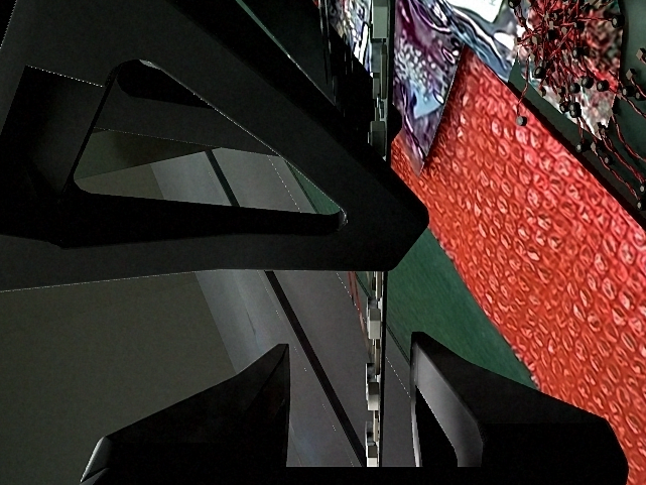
Query: 9 inches — is pixel 489,232 closer than that to the camera?
Result: nope
Query: Can you see whether the red wired dark component near 631,76 or the black circuit board strip near 380,133 is farther from the camera?
Result: the red wired dark component
Query: Give me the depth of pixel 454,175.
Result: about 18.3 inches
Query: What distance is pixel 468,353 from the camera at?
Result: about 20.3 inches
Query: Camera distance of pixel 379,171?
Result: about 5.3 inches
